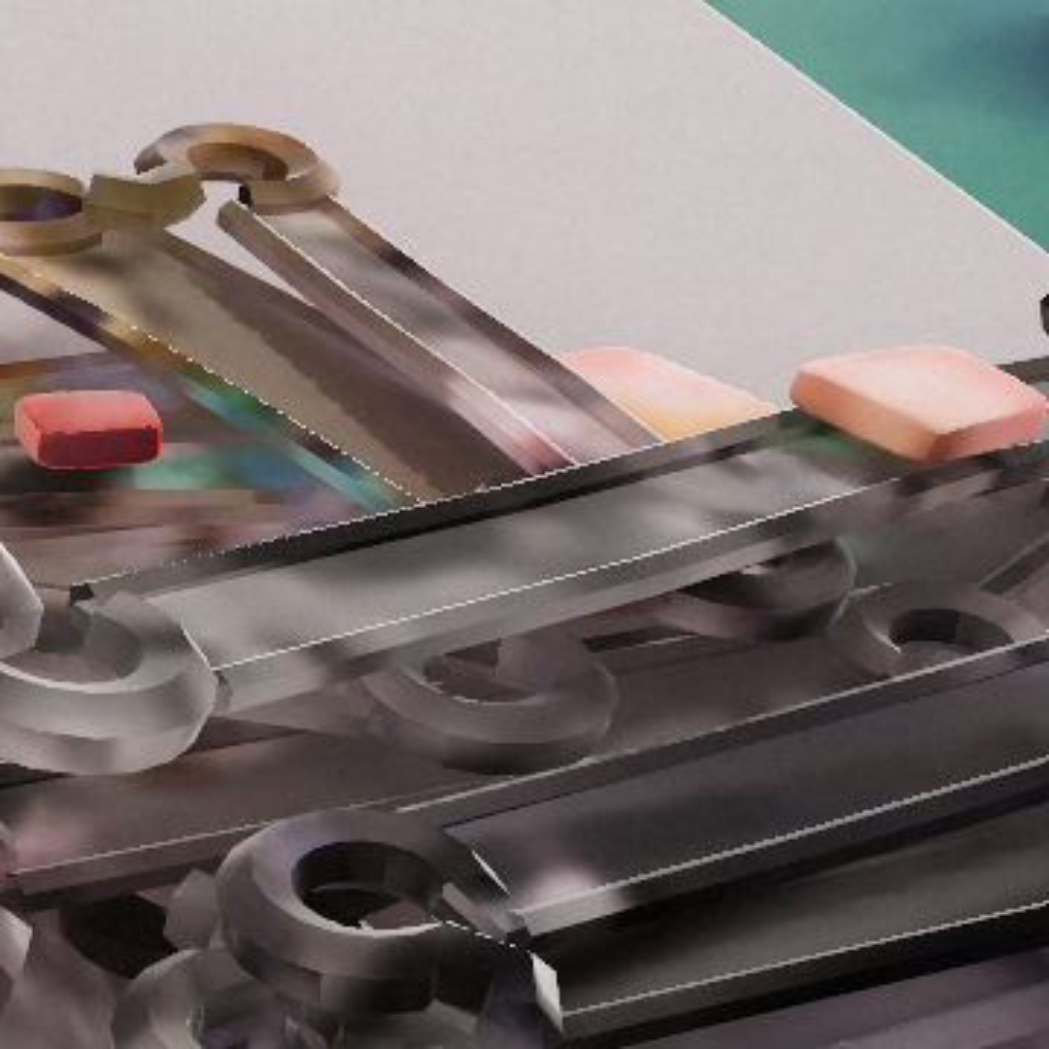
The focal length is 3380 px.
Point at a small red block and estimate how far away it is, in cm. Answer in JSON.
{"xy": [103, 426], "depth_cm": 29.3}
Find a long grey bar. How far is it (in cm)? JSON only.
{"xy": [240, 598], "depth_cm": 23.1}
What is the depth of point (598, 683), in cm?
25.6
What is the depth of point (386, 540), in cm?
24.4
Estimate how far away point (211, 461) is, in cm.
30.3
